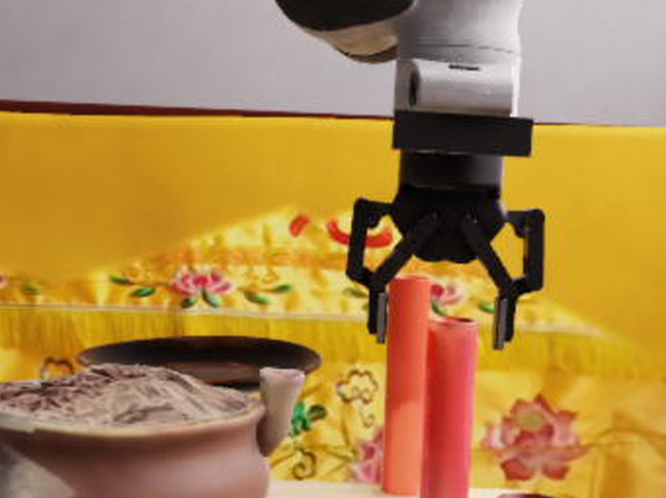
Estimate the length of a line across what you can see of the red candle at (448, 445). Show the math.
Actual span ≈ 3.5 cm
Endpoints: (422, 444), (470, 447)
Span in the image = √((470 − 422)² + (447 − 444)²) = 48 px
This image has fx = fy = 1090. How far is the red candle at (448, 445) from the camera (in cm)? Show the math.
Distance from the camera = focal length × actual span ÷ span in the image = 1090 × 3.5 ÷ 48 = 79.5 cm
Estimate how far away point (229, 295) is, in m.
1.264
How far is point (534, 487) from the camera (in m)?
1.316
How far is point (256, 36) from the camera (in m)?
2.007
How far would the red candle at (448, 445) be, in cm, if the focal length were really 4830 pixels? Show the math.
Distance from the camera = focal length × actual span ÷ span in the image = 4830 × 3.5 ÷ 48 = 352.2 cm
